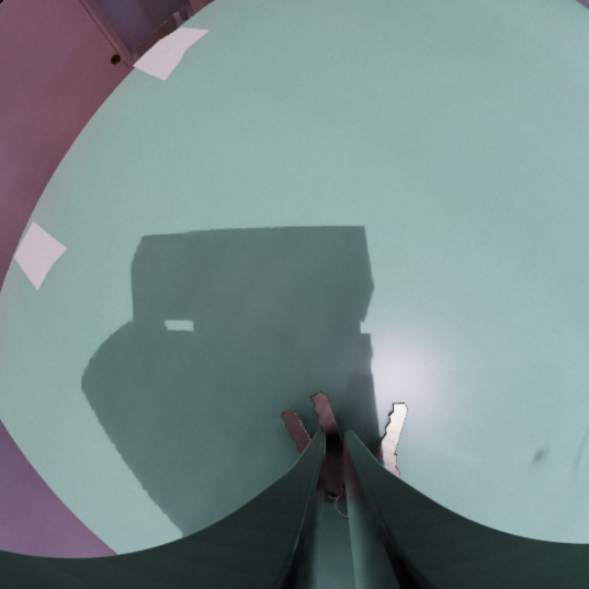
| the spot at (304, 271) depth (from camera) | 11.6 centimetres |
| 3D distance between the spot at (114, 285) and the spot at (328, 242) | 9.9 centimetres |
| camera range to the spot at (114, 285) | 12.7 centimetres |
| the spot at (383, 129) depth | 11.9 centimetres |
